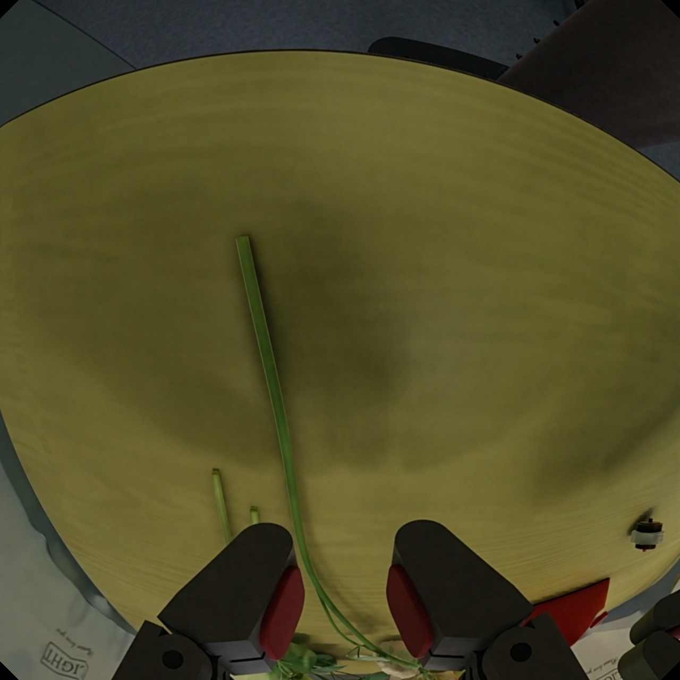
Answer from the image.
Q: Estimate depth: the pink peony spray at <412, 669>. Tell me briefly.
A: Looks like 7.4 in.
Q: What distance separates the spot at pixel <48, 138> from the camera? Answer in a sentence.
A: The spot at pixel <48, 138> sits about 3.7 in away.
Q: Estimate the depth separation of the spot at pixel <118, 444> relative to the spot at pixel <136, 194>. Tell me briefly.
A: Estimated 1.5 in.
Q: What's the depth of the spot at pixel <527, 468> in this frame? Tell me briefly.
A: Depth: 6.0 in.
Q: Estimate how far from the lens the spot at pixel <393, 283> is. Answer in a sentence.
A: The camera is 4.8 in from the spot at pixel <393, 283>.
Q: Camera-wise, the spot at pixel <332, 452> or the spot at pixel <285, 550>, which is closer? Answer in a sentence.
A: The spot at pixel <285, 550> is in front.
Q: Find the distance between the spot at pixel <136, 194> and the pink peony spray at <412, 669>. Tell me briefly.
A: Somewhere around 16.5 in.
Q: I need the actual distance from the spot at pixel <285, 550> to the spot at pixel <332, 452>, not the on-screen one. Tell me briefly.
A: ~2.5 in
